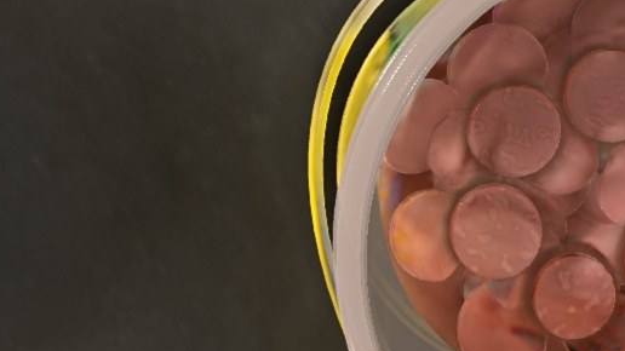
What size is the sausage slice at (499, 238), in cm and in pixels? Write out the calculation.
Physical size: about 3.5 cm
Endpoints: (474, 188), (517, 273)
Size in the image = sqrt((517 - 474)^2 + (273 - 188)^2) = 95 px
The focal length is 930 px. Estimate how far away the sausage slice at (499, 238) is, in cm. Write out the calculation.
Depth = focal length * physical size / size in the image = 930 * 3.5 / 95 = 34.3 cm
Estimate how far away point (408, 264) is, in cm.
33.4
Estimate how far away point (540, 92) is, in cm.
34.1
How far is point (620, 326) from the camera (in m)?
0.347
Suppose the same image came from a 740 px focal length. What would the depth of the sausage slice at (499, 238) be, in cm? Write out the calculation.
Depth = focal length * physical size / size in the image = 740 * 3.5 / 95 = 27.3 cm
